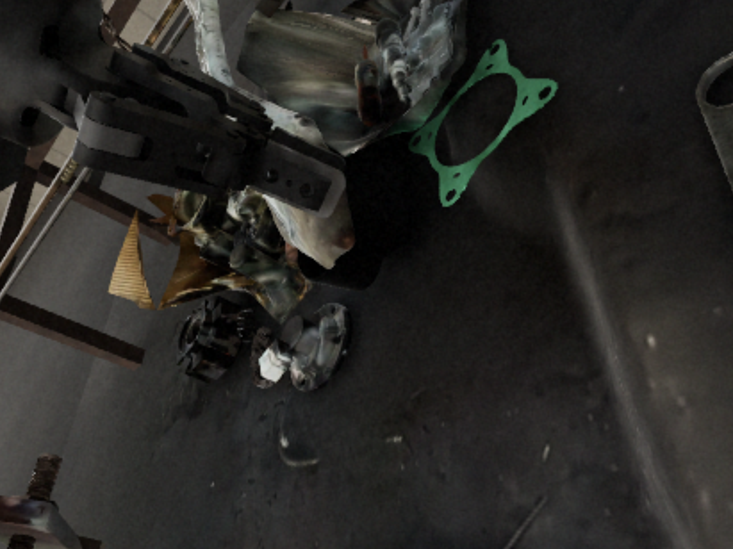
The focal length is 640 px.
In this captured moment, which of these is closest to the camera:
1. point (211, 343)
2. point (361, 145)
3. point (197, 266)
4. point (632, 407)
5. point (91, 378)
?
point (632, 407)

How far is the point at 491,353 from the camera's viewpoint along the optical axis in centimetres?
34.8

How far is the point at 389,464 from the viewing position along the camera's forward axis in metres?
0.37

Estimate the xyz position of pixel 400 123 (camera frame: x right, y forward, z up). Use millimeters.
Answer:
(19, 364, 85)

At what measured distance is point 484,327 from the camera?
0.36 m

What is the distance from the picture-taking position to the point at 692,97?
24.7 centimetres

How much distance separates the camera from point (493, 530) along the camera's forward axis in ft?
0.98

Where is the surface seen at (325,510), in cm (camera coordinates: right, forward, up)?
(-2.6, 39.7, -14.6)

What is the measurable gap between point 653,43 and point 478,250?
153 millimetres

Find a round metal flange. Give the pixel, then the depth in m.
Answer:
[305, 339], 0.455 m

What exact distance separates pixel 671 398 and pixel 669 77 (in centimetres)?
13.1

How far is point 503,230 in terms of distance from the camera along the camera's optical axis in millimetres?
383

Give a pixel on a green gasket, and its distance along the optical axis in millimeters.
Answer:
[530,86], 322 millimeters

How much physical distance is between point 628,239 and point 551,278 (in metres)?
0.10

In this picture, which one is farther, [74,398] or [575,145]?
[74,398]

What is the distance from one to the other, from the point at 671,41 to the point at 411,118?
0.14m

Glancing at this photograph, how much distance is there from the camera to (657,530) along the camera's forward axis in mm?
241

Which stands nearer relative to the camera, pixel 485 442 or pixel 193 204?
pixel 485 442

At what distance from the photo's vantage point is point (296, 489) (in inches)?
16.90
